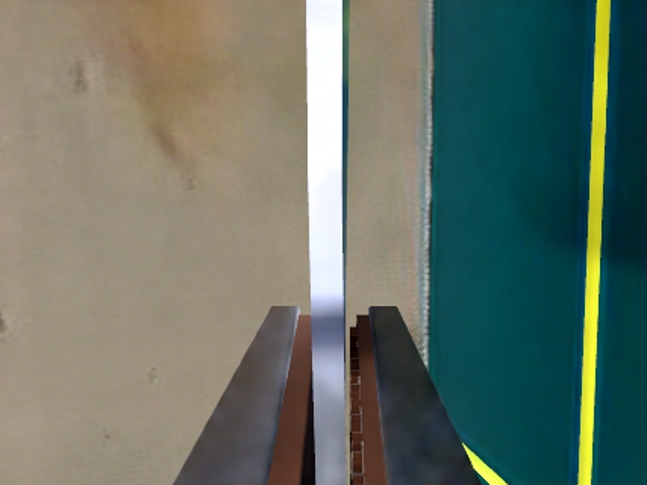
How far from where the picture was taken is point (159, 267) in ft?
1.42

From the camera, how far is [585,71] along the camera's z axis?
0.34 m

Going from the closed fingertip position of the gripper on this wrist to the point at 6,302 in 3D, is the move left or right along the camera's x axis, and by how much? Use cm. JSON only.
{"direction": "left", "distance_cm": 17.5}

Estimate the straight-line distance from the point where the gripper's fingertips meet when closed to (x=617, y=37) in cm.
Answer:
27.1

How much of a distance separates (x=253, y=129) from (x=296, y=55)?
58 mm

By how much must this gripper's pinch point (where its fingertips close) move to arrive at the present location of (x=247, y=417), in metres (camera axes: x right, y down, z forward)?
(-0.010, -0.003, -0.034)

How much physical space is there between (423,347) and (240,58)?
0.26 metres

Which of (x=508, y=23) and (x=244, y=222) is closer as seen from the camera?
(x=508, y=23)

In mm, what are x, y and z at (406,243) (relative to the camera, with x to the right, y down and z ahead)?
(63, 1, 527)

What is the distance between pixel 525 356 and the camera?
0.41 metres

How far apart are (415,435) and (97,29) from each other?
0.38m

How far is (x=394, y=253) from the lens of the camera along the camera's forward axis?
522mm

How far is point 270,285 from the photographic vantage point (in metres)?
0.47

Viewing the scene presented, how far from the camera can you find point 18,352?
399 mm

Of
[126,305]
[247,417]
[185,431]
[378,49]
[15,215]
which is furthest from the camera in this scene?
[378,49]

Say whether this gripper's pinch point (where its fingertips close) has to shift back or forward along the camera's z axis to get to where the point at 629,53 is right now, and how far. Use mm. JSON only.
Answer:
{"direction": "forward", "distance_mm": 200}

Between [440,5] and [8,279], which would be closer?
[8,279]

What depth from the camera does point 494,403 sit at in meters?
0.45

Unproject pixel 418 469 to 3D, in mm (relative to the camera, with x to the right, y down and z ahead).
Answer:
(9, 21, 65)

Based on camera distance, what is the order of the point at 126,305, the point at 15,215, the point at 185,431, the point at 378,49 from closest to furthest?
the point at 15,215 → the point at 126,305 → the point at 185,431 → the point at 378,49

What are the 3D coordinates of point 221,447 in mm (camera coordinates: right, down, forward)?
(-10, 20, 69)

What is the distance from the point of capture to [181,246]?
1.439 ft

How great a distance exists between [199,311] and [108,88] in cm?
14.5

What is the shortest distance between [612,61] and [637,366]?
139mm

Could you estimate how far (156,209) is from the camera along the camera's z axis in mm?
428

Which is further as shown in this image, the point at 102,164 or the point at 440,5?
the point at 440,5
